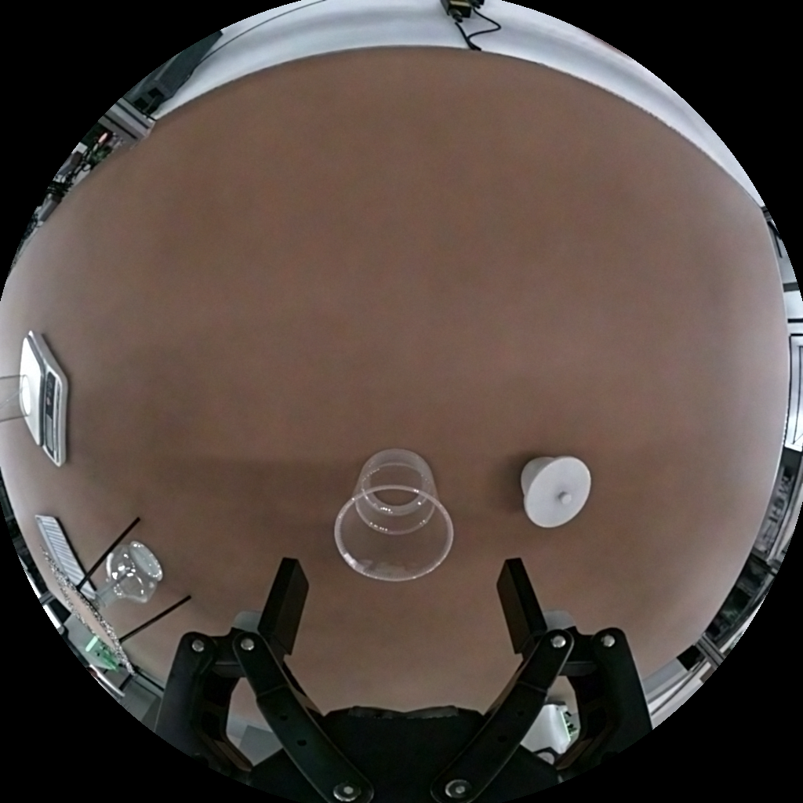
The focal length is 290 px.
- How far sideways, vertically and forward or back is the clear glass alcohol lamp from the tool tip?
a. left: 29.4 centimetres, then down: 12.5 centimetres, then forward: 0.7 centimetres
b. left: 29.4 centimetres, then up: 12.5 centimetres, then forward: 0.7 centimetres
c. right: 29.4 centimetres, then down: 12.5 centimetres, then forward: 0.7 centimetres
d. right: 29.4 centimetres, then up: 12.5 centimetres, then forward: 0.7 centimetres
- a
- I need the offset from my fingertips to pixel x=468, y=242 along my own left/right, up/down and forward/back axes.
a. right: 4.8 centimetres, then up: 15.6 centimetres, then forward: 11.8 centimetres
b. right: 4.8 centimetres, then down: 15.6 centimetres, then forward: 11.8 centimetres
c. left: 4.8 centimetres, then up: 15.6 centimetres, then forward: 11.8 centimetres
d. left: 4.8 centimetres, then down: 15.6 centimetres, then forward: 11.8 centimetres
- a
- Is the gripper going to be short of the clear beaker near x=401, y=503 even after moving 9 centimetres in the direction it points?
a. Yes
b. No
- b
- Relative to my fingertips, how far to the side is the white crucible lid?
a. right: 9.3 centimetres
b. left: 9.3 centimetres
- a
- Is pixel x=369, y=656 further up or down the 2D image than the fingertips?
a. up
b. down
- b
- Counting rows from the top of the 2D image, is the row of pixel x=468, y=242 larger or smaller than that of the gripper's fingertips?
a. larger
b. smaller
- b
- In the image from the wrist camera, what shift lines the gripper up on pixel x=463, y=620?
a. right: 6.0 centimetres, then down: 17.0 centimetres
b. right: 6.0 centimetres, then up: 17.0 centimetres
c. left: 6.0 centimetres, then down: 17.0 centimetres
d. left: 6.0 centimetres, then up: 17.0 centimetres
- a
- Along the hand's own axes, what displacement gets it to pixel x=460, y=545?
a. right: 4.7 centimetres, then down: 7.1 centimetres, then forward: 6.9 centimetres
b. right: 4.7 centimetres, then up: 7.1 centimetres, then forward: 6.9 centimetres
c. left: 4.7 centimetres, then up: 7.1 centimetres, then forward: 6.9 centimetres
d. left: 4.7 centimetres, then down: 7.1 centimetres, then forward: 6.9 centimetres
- a
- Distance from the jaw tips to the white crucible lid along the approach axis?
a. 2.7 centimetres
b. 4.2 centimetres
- b
